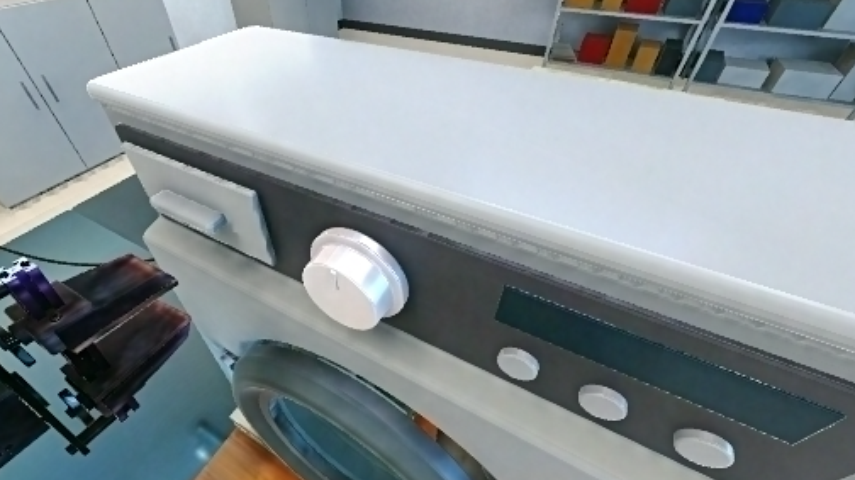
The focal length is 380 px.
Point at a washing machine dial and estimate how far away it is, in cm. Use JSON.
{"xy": [345, 275], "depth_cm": 15.0}
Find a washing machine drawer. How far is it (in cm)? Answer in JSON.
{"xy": [199, 197], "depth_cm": 20.5}
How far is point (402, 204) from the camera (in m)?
0.142
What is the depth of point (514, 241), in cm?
12.6
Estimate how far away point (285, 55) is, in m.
0.237
